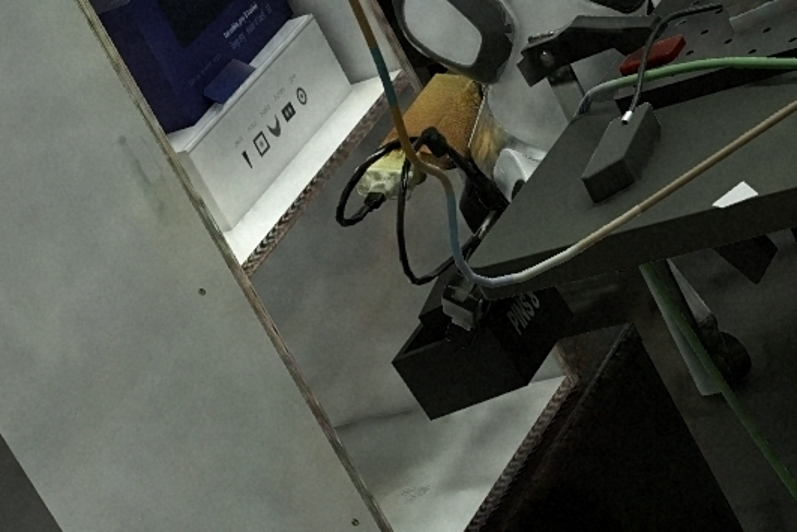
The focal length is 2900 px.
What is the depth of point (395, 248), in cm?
239.8
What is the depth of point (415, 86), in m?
2.29
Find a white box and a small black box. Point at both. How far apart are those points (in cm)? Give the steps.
White box: pixel (236, 181), depth ≈ 217.8 cm
Small black box: pixel (443, 382), depth ≈ 225.2 cm
Offset in the image plane ≈ 21.7 cm
Depth offset = 225.2 - 217.8 = 7.4 cm
Distance = √(offset in the image plane² + depth offset²) = √(21.7² + 7.4²) = 22.9 cm
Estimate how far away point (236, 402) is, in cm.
216.3
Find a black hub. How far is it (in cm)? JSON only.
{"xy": [631, 152], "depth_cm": 158.8}
